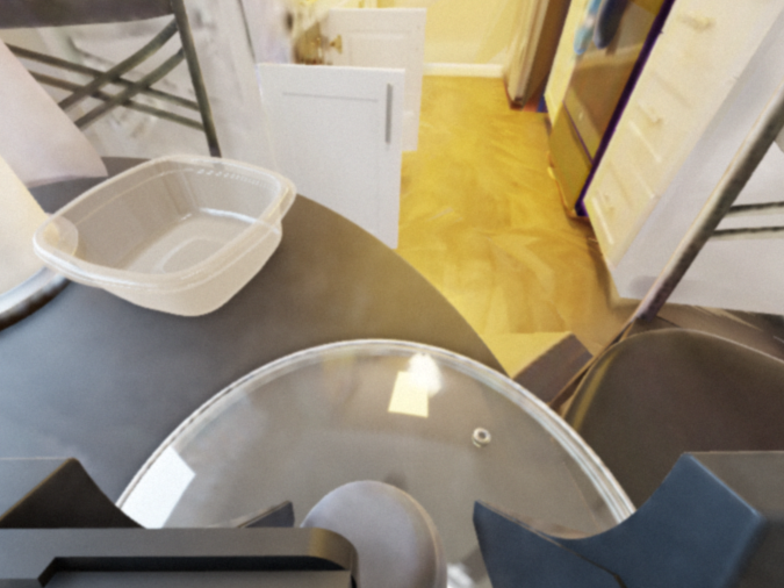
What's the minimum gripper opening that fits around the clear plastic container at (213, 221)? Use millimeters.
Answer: I'd say 161mm.
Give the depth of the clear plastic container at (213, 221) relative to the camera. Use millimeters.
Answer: 370mm.
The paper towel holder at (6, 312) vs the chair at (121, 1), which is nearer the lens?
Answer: That's the paper towel holder.
